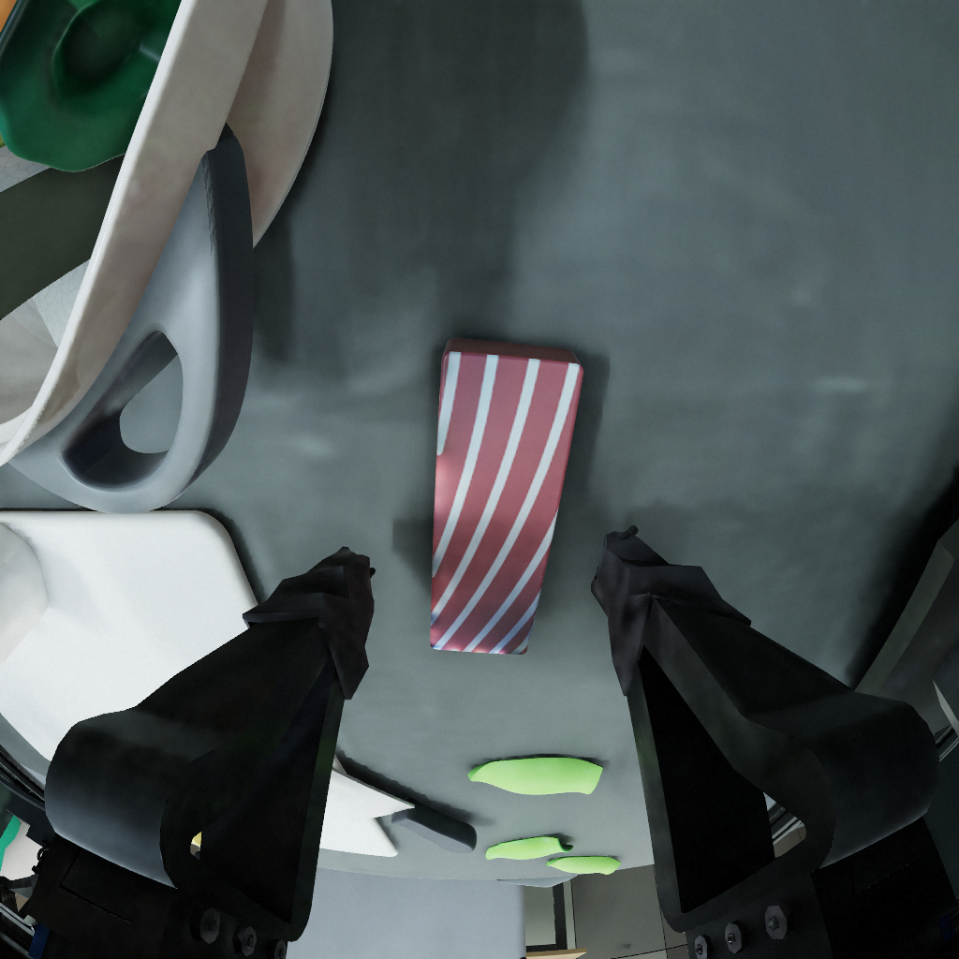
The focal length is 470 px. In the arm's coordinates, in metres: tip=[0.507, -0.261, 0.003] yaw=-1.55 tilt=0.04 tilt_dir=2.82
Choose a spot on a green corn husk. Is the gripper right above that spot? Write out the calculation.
Green corn husk: pixel (550, 846)
Spot straight below the gripper: (483, 538)
Error right in the picture ≈ 0.040 m
Error up in the picture ≈ -0.232 m
Picture right, in the arm's axes = (cos(yaw), sin(yaw)) = (cos(-1.55), sin(-1.55)) = (0.021, -1.000)
Picture up, in the arm's axes = (-sin(yaw), cos(yaw)) = (1.000, 0.021)
Move = error right × picture right + error up × picture up = 0.040 × (0.021, -1.000) + (-0.232) × (1.000, 0.021) = (-0.231, -0.045) m
Target = tip + move = (0.507, -0.261) + (-0.231, -0.045) = (0.276, -0.306) m
Length of the move = √((-0.231)² + (-0.045)²) = 0.235 m
Lined up (within 0.02 m)? 0.235 ≥ 0.02, so no
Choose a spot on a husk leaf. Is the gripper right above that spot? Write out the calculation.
Husk leaf: pixel (586, 780)
Spot straight below the gripper: (483, 538)
Error right in the picture ≈ 0.043 m
Error up in the picture ≈ -0.125 m
Picture right, in the arm's axes = (cos(yaw), sin(yaw)) = (cos(-1.55), sin(-1.55)) = (0.021, -1.000)
Picture up, in the arm's axes = (-sin(yaw), cos(yaw)) = (1.000, 0.021)
Move = error right × picture right + error up × picture up = 0.043 × (0.021, -1.000) + (-0.125) × (1.000, 0.021) = (-0.124, -0.046) m
Target = tip + move = (0.507, -0.261) + (-0.124, -0.046) = (0.383, -0.307) m
Length of the move = √((-0.124)² + (-0.046)²) = 0.132 m
Lined up (within 0.02 m)? 0.132 ≥ 0.02, so no
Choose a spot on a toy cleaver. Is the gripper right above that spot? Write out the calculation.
Toy cleaver: pixel (433, 823)
Spot straight below the gripper: (483, 538)
Error right in the picture ≈ -0.025 m
Error up in the picture ≈ -0.172 m
Picture right, in the arm's axes = (cos(yaw), sin(yaw)) = (cos(-1.55), sin(-1.55)) = (0.021, -1.000)
Picture up, in the arm's axes = (-sin(yaw), cos(yaw)) = (1.000, 0.021)
Move = error right × picture right + error up × picture up = -0.025 × (0.021, -1.000) + (-0.172) × (1.000, 0.021) = (-0.173, 0.021) m
Target = tip + move = (0.507, -0.261) + (-0.173, 0.021) = (0.334, -0.240) m
Length of the move = √((-0.173)² + 0.021²) = 0.174 m
Lined up (within 0.02 m)? 0.174 ≥ 0.02, so no
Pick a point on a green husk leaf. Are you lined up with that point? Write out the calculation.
Green husk leaf: pixel (581, 866)
Spot straight below the gripper: (483, 538)
Error right in the picture ≈ 0.070 m
Error up in the picture ≈ -0.295 m
Picture right, in the arm's axes = (cos(yaw), sin(yaw)) = (cos(-1.55), sin(-1.55)) = (0.021, -1.000)
Picture up, in the arm's axes = (-sin(yaw), cos(yaw)) = (1.000, 0.021)
Move = error right × picture right + error up × picture up = 0.070 × (0.021, -1.000) + (-0.295) × (1.000, 0.021) = (-0.294, -0.076) m
Target = tip + move = (0.507, -0.261) + (-0.294, -0.076) = (0.213, -0.337) m
Length of the move = √((-0.294)² + (-0.076)²) = 0.304 m
Lined up (within 0.02 m)? 0.304 ≥ 0.02, so no
